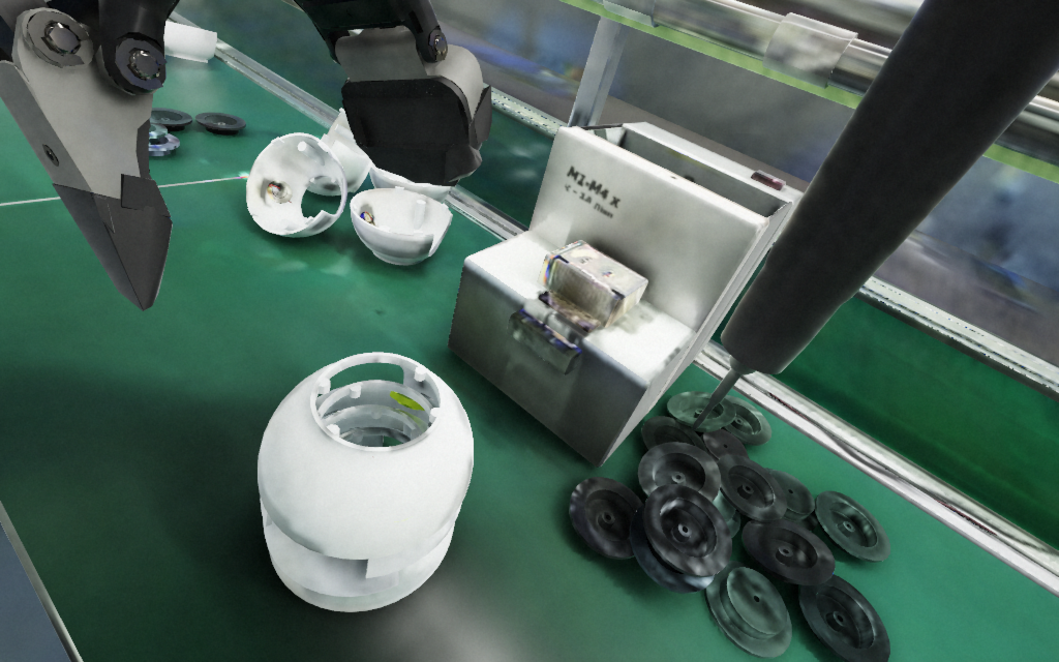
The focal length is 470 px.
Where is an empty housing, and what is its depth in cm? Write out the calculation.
Pixel: (280, 215)
Opposite edges: (296, 133), (296, 236)
Apparent span = 236 − 133 = 103 px
Physical span ≈ 7.8 cm
Distance = focal length × physical span / apparent span = 470 × 7.8 / 103 = 35.6 cm
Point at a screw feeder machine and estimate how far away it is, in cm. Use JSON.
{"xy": [585, 340], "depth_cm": 22.8}
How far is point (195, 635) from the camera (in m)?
0.16
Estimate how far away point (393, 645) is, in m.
0.17
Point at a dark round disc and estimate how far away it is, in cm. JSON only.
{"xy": [707, 543], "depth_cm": 21.4}
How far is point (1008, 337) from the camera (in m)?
0.66
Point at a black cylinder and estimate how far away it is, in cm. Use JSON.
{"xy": [976, 82], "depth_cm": 11.2}
